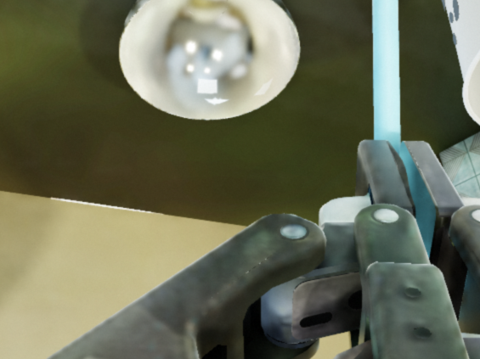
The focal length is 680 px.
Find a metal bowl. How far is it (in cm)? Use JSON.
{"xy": [175, 42], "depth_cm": 50.9}
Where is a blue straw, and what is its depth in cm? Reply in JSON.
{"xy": [383, 93], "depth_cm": 17.6}
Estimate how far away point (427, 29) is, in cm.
53.7
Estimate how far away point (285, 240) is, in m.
0.121
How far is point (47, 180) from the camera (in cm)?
64.0
